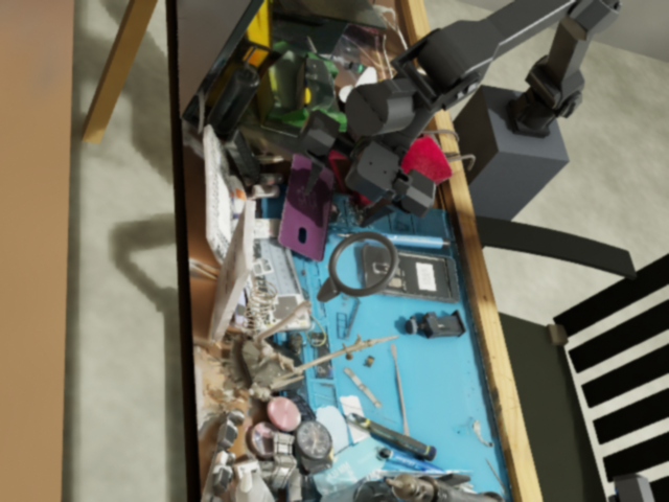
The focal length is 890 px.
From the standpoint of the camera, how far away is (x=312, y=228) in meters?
1.186

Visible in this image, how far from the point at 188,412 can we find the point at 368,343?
223 millimetres

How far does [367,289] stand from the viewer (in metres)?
0.928

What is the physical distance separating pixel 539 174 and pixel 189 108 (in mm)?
646

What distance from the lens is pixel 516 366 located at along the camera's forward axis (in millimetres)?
1673

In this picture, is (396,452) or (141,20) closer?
(396,452)

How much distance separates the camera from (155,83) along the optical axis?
2208 mm

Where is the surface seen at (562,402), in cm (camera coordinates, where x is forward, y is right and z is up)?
(168.1, 43.3, -28.6)

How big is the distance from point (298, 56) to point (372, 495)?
2.064 ft

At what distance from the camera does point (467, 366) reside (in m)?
1.193

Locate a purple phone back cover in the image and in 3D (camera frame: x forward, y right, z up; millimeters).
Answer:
[306,215], at (1189, -37, 47)

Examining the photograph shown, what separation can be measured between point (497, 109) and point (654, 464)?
2.239 ft

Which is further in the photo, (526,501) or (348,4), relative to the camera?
(348,4)

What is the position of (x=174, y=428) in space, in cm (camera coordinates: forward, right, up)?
(177.8, -32.2, -35.5)

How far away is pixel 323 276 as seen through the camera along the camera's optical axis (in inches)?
46.33

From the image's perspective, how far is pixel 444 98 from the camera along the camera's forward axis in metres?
0.992

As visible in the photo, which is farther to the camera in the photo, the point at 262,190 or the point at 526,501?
the point at 262,190

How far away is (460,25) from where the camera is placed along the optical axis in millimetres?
1007
